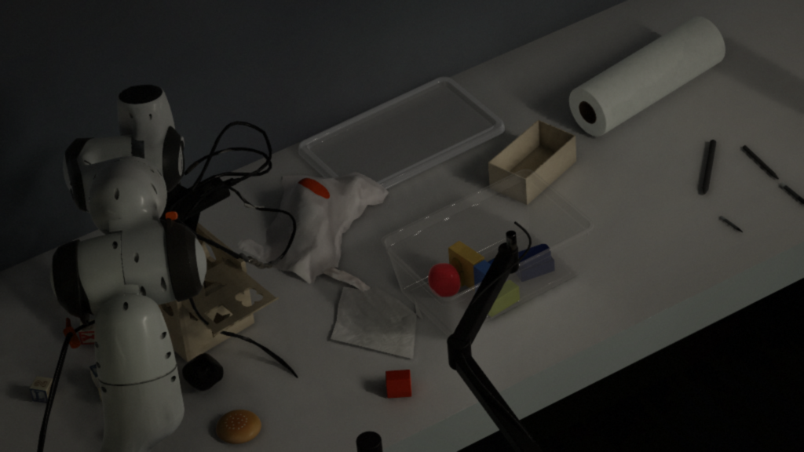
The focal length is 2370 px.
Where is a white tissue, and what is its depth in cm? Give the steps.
Location: (392, 333)
Edge pixels: (337, 309), (415, 328)
Apparent size = √((415 - 337)² + (328 - 309)²) = 80 px
Actual size ≈ 14.2 cm
Distance from the camera = focal length × actual size / apparent size = 2370 × 14.2 / 80 = 420.7 cm
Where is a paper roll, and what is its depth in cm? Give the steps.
Location: (646, 82)
Edge pixels: (575, 119), (719, 32)
Apparent size = √((719 - 575)² + (119 - 32)²) = 168 px
Actual size ≈ 32.6 cm
Distance from the camera = focal length × actual size / apparent size = 2370 × 32.6 / 168 = 459.9 cm
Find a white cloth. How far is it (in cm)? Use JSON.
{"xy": [320, 239], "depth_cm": 408.9}
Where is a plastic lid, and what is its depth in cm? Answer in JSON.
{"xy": [448, 133], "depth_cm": 435.1}
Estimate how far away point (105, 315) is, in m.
3.248
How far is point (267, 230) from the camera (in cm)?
418.5
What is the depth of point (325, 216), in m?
4.129
